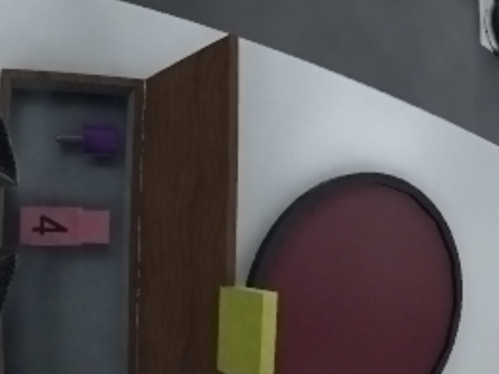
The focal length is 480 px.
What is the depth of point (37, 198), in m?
0.251
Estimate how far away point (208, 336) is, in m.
0.189
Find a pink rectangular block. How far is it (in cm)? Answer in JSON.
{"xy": [47, 233], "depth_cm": 24.2}
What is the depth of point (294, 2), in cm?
122.3
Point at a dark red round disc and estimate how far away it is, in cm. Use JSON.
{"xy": [371, 344], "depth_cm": 31.3}
